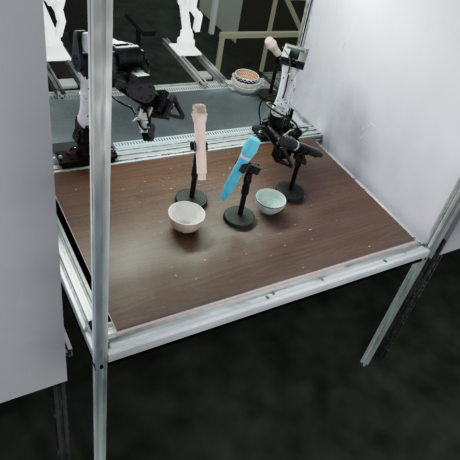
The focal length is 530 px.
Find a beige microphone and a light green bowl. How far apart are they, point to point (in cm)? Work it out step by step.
Beige microphone: pixel (198, 121), depth ≈ 163.7 cm
Light green bowl: pixel (270, 196), depth ≈ 189.9 cm
Offset in the image plane ≈ 30.7 cm
Depth offset = 189.9 - 163.7 = 26.2 cm
Straight-line distance = √(offset in the image plane² + depth offset²) = √(30.7² + 26.2²) = 40.4 cm
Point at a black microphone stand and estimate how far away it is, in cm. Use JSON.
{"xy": [296, 193], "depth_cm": 197.2}
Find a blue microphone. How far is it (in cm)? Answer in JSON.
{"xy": [251, 143], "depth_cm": 160.5}
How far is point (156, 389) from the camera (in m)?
2.114
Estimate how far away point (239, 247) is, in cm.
171.3
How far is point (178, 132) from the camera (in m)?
2.144
